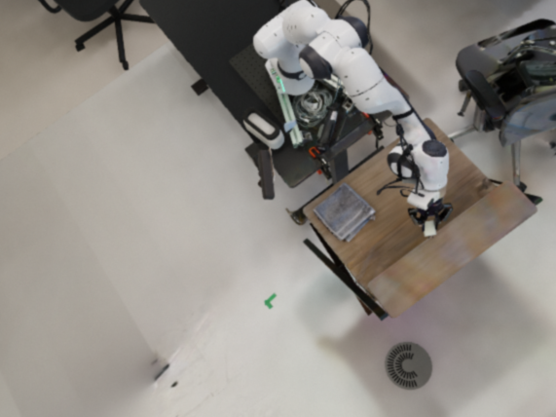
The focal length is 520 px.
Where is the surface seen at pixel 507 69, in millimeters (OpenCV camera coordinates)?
(1022, -618, 2353)

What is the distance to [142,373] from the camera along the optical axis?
265.6 cm

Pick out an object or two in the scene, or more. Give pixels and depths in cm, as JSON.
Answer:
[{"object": "gray towel", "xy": [344, 223], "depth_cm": 199.5}, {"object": "white rounded container", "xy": [267, 130], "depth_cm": 203.0}]

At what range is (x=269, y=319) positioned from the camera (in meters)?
2.649

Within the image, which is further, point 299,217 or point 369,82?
point 299,217

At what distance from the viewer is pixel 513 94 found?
2317 mm

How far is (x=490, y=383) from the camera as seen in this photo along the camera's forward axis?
2421 mm

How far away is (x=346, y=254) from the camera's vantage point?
197.7 centimetres

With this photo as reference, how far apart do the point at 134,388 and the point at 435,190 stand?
6.160 ft

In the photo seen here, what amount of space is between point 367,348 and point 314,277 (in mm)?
433

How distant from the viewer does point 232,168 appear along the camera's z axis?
292.9 centimetres

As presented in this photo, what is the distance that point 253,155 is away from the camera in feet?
6.734

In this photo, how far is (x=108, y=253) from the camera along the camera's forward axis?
2881 millimetres

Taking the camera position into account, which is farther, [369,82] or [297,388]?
[297,388]

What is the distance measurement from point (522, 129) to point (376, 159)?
2.182 ft

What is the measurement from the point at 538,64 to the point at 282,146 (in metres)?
1.100

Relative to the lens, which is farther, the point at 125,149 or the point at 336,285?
the point at 125,149

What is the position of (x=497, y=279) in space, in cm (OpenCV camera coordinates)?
(105.8, 34.1, 255.3)
